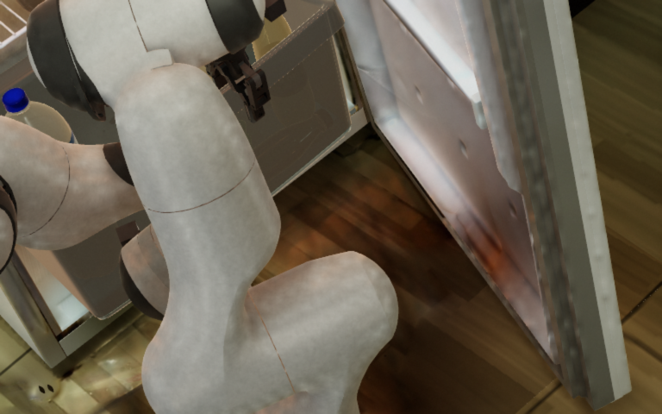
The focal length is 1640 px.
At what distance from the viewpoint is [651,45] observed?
2.463m

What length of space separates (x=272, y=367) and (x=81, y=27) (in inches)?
14.09

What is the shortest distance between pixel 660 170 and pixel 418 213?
1.137 ft

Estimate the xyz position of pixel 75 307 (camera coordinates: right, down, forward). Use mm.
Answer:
(-354, 139, 2270)

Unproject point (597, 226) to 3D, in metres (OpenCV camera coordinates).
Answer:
(0.292, 0.021, 1.789)

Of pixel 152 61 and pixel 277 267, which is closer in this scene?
pixel 152 61

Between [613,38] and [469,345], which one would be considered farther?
[613,38]

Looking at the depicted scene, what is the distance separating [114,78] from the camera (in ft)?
4.716

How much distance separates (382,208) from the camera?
2371 millimetres

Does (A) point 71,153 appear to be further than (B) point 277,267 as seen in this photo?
No

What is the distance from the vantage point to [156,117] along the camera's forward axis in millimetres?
1393

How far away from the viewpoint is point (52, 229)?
63.26 inches

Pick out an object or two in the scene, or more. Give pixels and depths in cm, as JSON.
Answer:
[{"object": "fridge door", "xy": [516, 164], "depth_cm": 174.6}]

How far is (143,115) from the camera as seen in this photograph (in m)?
1.396

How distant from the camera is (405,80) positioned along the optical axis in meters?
2.195

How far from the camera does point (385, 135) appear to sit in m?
2.329

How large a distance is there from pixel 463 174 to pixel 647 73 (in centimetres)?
43.9

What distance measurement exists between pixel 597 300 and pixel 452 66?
31.6 cm
